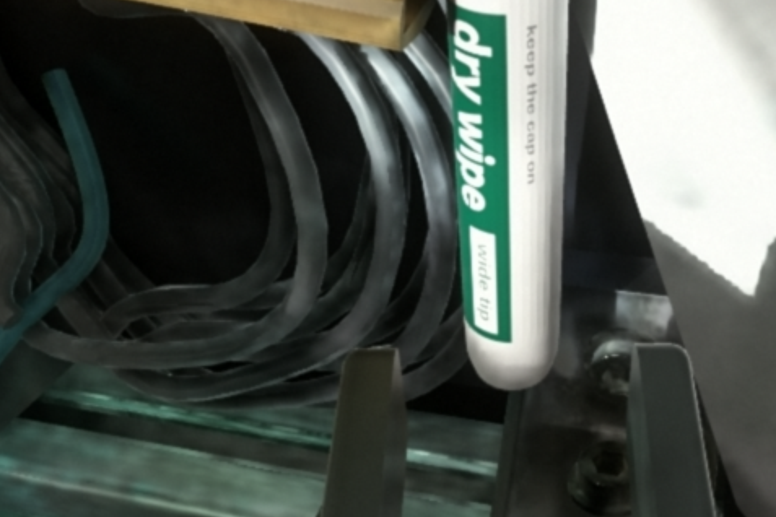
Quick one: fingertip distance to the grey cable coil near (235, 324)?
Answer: 102 millimeters
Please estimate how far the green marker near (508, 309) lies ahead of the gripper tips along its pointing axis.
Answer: 30 millimeters
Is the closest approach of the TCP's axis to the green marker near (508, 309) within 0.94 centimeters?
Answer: no
